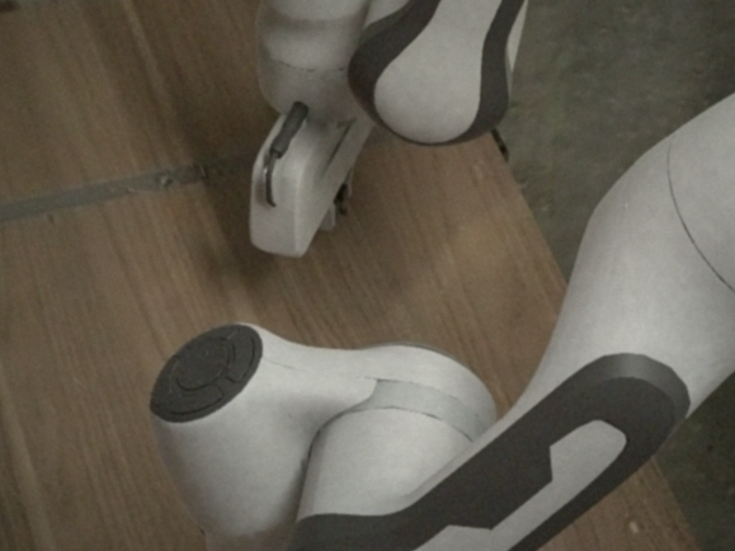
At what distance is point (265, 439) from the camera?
5.268 ft

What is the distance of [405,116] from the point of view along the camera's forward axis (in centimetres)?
184.4

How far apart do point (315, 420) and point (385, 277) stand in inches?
19.29

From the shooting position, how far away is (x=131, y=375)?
2.023 meters

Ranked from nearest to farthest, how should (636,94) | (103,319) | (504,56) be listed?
(504,56) → (103,319) → (636,94)

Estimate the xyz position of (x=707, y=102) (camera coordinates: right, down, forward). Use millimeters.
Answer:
(293, -149, 2610)

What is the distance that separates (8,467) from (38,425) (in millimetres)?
40

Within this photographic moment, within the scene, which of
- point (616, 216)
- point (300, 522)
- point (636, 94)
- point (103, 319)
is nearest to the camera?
point (616, 216)

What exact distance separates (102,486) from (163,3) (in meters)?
0.488

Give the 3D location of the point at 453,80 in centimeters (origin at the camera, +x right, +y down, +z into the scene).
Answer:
(5.2, -11.7, 182.6)

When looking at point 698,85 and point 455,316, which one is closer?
point 455,316

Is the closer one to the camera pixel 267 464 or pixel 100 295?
pixel 267 464

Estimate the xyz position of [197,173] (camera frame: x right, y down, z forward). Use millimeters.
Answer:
(-121, -73, 2165)

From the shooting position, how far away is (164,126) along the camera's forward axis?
2200mm

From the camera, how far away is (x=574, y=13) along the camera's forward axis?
98.21 inches

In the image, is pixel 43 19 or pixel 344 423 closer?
pixel 344 423

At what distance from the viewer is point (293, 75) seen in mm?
1957

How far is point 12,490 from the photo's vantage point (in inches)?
76.72

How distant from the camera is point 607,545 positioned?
192.3 cm

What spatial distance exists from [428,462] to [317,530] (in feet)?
0.230

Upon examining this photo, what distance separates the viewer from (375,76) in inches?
72.41

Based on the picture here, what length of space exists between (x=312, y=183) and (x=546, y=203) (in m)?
0.684

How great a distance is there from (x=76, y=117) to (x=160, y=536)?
0.405 metres
